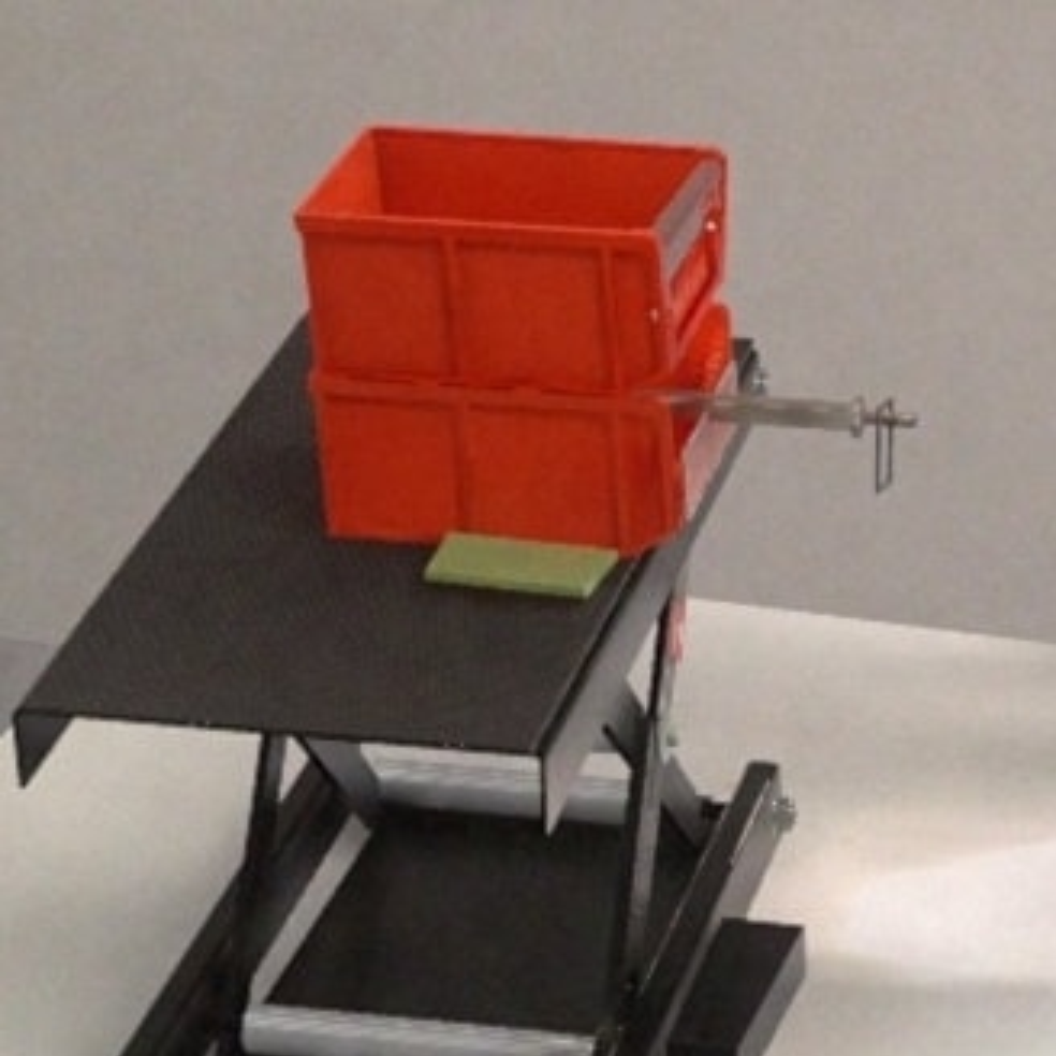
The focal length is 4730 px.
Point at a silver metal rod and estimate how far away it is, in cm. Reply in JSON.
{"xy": [832, 420], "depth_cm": 208.9}
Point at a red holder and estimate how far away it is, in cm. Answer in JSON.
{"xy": [622, 462], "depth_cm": 206.2}
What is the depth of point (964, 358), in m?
3.819
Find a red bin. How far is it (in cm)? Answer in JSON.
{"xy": [468, 288], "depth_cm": 203.9}
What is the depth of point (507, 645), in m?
2.024
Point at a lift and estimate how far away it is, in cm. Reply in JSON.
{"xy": [526, 899], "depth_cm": 235.3}
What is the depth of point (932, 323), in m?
3.812
